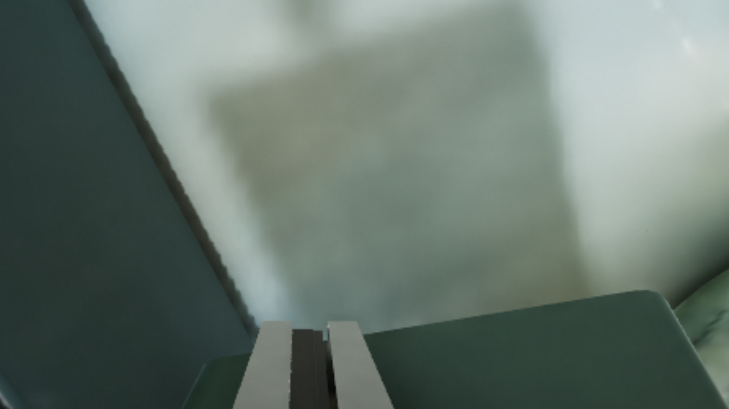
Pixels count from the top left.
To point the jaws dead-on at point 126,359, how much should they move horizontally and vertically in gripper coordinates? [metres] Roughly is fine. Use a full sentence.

To center point 126,359 on the tool axis, the gripper moves 0.04 metres to the left and 0.02 metres down.

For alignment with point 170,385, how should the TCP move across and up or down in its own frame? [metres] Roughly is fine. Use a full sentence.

The sideways and vertical offset from the gripper's axis to point 170,385 is 0.03 metres to the left and 0.03 metres down.

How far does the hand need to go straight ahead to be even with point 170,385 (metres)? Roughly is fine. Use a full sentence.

Only counting the approach direction, point 170,385 is forward of the fingertip plane by 0.06 metres.

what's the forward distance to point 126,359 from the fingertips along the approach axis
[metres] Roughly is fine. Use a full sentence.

For the fingertips to be even with point 126,359, the arm must advance 0.05 metres.

